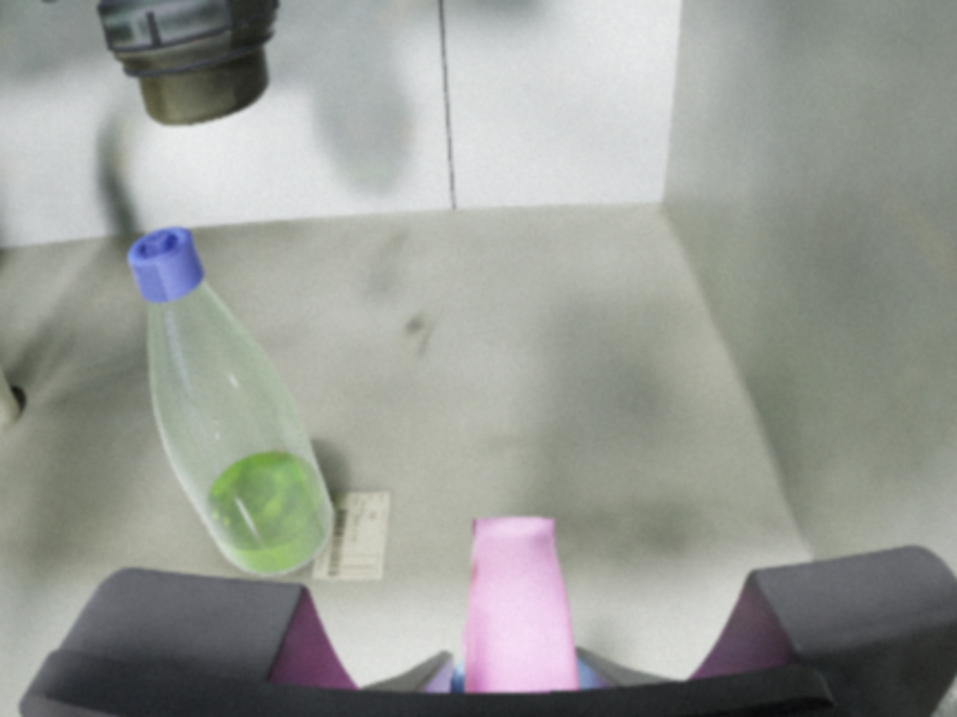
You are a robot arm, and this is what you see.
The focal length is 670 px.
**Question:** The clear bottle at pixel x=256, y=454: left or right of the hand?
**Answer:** left

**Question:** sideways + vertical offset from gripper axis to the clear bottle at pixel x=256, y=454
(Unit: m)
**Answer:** left by 0.109; down by 0.026

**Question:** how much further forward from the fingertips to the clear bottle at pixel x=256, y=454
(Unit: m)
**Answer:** 0.134

